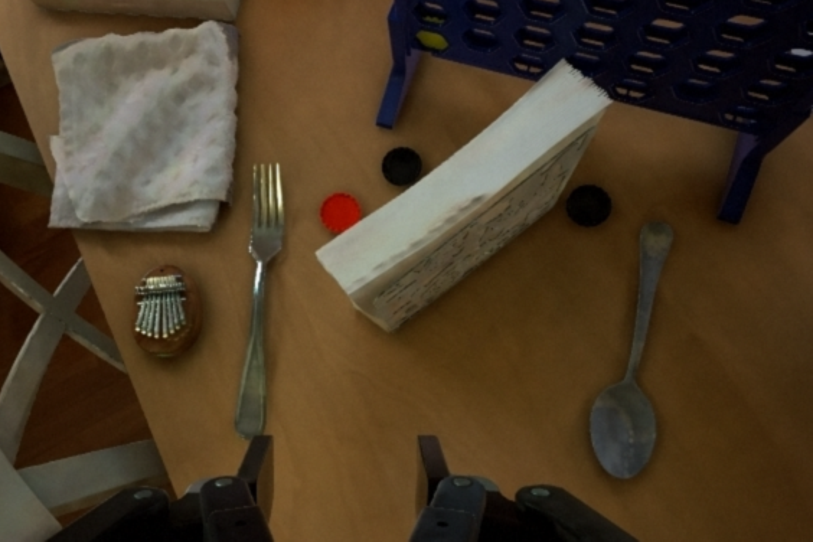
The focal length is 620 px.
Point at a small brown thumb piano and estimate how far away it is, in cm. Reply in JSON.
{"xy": [163, 304], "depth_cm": 46.8}
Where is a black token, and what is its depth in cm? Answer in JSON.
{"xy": [410, 163], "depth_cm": 48.5}
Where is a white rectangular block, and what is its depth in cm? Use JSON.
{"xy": [571, 156], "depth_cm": 34.9}
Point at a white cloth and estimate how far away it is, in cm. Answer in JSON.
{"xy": [108, 153], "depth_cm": 49.9}
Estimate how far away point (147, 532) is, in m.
0.144
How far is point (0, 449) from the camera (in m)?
0.413
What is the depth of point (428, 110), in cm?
49.9
